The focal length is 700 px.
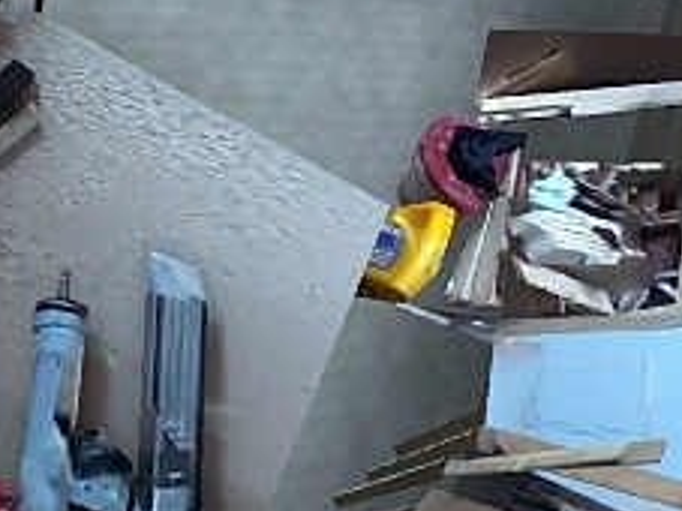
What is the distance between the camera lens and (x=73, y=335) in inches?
32.50

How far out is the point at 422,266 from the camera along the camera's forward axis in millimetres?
1867

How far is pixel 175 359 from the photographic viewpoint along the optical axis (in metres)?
0.869

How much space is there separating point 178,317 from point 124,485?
214mm

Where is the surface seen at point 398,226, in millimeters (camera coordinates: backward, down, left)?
(-1887, -68, -155)

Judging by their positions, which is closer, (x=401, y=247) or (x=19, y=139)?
(x=19, y=139)

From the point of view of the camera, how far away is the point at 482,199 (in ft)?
6.503

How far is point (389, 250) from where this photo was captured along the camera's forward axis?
1847mm

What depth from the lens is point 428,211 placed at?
1940 mm

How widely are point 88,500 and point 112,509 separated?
0.027 metres

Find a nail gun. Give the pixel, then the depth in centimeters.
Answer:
(163, 446), 82.0 centimeters

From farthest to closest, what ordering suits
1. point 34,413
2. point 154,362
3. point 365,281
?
1. point 365,281
2. point 154,362
3. point 34,413

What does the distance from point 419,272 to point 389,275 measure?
0.091 meters

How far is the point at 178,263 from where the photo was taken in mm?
921

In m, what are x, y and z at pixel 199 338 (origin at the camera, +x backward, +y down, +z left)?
(-0.890, 0.107, 0.174)

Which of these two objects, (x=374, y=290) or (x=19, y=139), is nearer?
(x=19, y=139)

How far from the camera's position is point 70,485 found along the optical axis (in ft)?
2.518

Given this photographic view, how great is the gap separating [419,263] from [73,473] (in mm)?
1221
